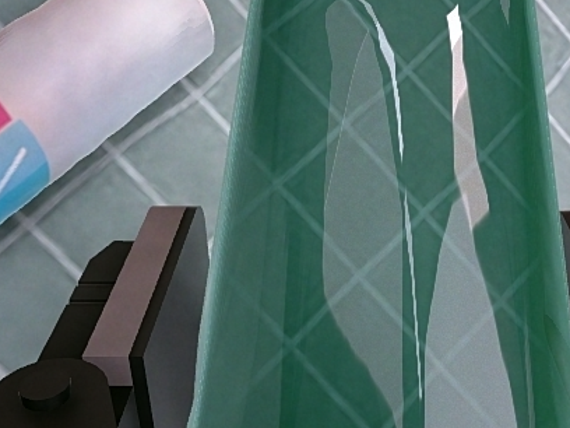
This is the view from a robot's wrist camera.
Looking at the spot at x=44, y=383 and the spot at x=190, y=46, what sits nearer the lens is the spot at x=44, y=383.
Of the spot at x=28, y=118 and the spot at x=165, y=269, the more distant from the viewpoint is the spot at x=28, y=118.
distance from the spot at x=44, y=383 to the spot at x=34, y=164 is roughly 8 inches
